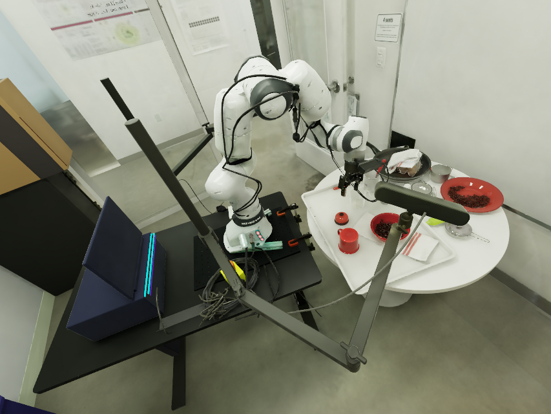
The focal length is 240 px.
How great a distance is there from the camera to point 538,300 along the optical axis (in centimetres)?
128.8

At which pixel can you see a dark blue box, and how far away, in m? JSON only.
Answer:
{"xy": [125, 272], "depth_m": 0.889}

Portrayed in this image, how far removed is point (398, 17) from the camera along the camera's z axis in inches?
50.97

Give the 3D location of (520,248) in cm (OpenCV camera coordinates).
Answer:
(138.9, 23.3, 125.2)

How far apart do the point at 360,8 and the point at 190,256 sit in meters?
1.77

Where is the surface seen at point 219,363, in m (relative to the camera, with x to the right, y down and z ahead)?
(-0.335, 0.959, 1.531)

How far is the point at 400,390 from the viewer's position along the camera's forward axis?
1216 millimetres

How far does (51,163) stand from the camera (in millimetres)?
1691

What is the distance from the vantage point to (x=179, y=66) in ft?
6.71

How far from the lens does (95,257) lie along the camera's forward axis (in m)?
0.78

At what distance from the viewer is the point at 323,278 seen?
1.77m

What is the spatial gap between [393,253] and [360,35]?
169.0 centimetres

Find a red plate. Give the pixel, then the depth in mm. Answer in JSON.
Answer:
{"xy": [487, 187], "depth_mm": 1106}

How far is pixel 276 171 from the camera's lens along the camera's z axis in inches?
114.82

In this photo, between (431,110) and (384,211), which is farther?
(431,110)

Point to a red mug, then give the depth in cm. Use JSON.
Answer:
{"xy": [346, 242], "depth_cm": 99.4}

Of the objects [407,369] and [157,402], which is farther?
[157,402]

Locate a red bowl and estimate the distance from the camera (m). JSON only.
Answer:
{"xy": [390, 216], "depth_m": 1.071}

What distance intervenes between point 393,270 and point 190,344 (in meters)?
1.42

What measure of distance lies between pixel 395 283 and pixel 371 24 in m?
1.55

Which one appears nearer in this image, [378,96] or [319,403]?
[319,403]
